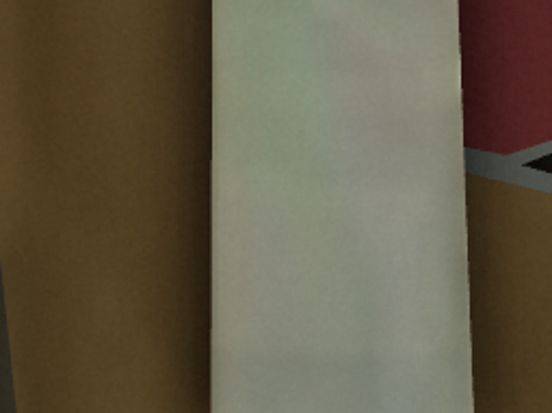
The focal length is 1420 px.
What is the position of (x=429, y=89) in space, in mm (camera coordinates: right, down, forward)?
(15, -12, 144)

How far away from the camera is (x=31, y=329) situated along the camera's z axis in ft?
0.50

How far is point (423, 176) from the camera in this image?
0.465ft

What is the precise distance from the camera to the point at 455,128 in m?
0.14

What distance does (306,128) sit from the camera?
0.14 meters

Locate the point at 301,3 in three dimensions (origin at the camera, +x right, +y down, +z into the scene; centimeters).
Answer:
(0.3, -2.1, 14.5)

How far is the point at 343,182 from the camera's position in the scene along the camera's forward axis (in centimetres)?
14.2

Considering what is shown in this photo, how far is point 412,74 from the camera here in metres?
0.14

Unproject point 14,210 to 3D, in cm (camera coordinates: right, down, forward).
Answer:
(-2.9, 0.0, 15.6)

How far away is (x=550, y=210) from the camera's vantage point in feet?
0.51

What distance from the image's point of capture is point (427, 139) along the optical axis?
142mm

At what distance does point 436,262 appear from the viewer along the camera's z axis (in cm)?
14.0
